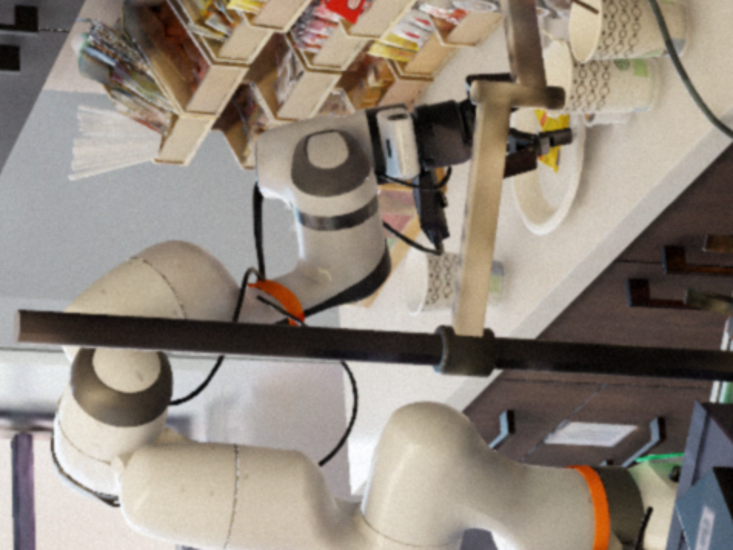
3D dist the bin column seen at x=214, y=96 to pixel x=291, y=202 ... 0.8 metres
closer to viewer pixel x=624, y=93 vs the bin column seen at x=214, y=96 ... pixel x=624, y=93
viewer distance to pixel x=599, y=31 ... 3.2 metres
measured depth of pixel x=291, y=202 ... 3.3 metres
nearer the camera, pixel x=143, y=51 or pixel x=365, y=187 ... pixel x=365, y=187
